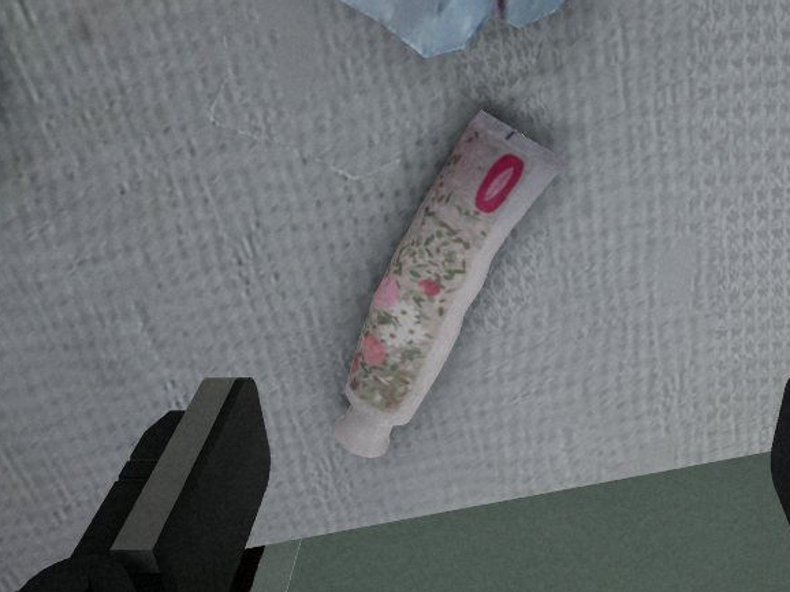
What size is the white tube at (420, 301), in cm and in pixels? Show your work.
True size ≈ 16.1 cm
Edge pixels: (354, 410), (524, 135)
Apparent size = √((524 − 354)² + (410 − 135)²) = 323 px
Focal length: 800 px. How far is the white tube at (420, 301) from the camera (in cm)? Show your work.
Depth = focal length × true size ÷ apparent size = 800 × 16.1 ÷ 323 = 39.9 cm
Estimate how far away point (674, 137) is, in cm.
37.0
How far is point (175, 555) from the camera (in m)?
0.098
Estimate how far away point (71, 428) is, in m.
0.439
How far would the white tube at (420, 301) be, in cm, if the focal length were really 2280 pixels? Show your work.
Depth = focal length × true size ÷ apparent size = 2280 × 16.1 ÷ 323 = 113.6 cm
